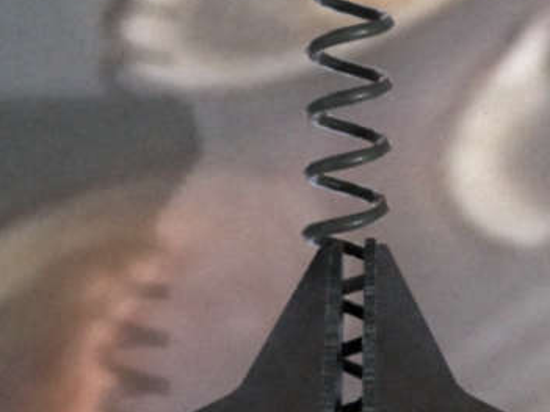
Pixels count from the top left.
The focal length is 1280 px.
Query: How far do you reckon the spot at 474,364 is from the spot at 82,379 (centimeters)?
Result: 5.2 cm.
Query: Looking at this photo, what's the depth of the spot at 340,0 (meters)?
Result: 0.127 m.
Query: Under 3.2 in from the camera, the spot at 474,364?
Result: No.
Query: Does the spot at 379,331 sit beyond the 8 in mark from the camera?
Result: No.
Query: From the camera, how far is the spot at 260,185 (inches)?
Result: 6.7 in.
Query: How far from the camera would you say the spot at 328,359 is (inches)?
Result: 4.2 in.
